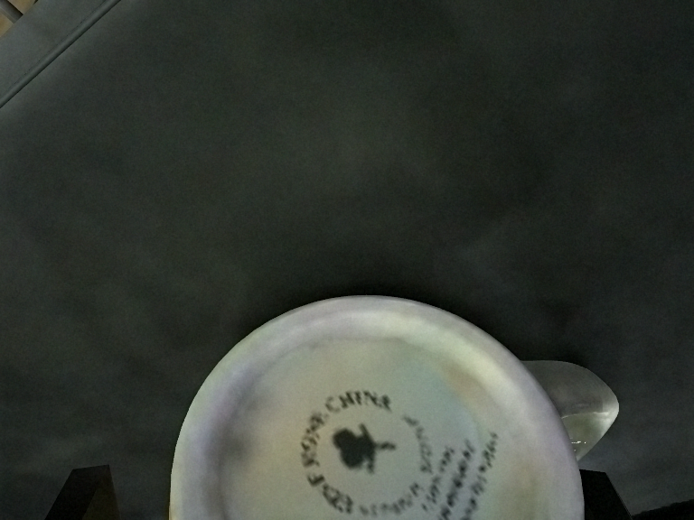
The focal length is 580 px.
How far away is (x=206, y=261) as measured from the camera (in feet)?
0.371

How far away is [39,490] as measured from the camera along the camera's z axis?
0.183 metres

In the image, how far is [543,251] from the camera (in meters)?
0.124

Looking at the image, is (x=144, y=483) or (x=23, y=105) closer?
(x=23, y=105)

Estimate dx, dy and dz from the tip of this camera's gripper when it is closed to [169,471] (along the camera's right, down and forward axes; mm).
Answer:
(-56, 25, 59)

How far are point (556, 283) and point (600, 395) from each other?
2.9cm

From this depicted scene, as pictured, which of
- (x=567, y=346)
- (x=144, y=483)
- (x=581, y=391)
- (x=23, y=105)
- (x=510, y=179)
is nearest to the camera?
(x=23, y=105)

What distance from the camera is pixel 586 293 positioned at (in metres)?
0.138

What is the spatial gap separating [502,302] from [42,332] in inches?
4.04

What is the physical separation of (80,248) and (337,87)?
0.185 feet

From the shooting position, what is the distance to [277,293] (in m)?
0.123

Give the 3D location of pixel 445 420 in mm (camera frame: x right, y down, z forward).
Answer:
(16, 27, 97)

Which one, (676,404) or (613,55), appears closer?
(613,55)

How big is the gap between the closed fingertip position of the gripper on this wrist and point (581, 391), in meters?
0.054

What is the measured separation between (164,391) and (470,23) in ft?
0.371

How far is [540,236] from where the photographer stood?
0.394 feet

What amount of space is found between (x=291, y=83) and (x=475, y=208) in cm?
4.5

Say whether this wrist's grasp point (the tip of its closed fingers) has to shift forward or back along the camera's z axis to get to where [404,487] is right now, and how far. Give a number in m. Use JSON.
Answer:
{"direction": "back", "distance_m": 0.036}

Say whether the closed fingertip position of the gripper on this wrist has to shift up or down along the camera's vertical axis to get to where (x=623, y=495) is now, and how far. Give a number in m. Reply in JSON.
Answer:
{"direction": "down", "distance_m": 0.065}

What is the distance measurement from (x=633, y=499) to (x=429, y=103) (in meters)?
0.256

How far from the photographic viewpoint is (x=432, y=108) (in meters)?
0.093

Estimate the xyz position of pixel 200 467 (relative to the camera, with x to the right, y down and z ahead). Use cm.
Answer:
(-2.2, 3.2, 8.9)

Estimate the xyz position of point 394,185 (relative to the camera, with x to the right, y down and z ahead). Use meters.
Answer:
(0.009, -0.013, 0.104)

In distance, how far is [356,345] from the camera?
0.106 metres

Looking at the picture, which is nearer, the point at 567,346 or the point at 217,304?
the point at 217,304

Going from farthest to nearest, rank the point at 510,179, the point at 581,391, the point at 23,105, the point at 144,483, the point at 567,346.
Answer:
the point at 144,483, the point at 567,346, the point at 581,391, the point at 510,179, the point at 23,105

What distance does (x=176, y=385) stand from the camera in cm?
14.6
